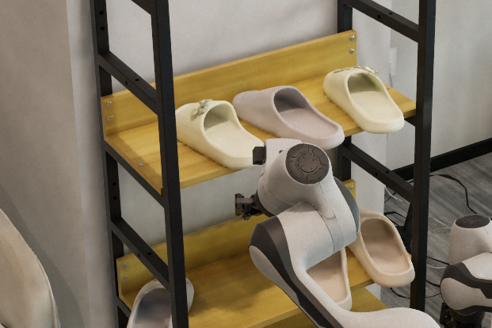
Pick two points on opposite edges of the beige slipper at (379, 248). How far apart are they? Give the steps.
Actual span ≈ 10.3 cm
Edge pixels: (361, 262), (399, 235)
Span in the image = √((399 - 361)² + (262 - 235)²) = 47 px
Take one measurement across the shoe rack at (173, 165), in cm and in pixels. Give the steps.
Actual span ≈ 65.3 cm
Edge pixels: (96, 90), (434, 63)
Span in the image = √((434 - 96)² + (90 - 63)²) = 339 px
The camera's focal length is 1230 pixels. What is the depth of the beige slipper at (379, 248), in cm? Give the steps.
Depth = focal length × actual span / span in the image = 1230 × 10.3 / 47 = 269.6 cm
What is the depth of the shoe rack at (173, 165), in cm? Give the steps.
Depth = focal length × actual span / span in the image = 1230 × 65.3 / 339 = 236.9 cm
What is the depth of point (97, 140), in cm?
243.3
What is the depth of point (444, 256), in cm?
346.8
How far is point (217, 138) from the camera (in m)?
2.310
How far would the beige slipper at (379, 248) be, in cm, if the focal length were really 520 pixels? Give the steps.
Depth = focal length × actual span / span in the image = 520 × 10.3 / 47 = 114.0 cm
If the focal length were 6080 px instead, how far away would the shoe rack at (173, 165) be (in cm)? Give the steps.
Depth = focal length × actual span / span in the image = 6080 × 65.3 / 339 = 1171.2 cm
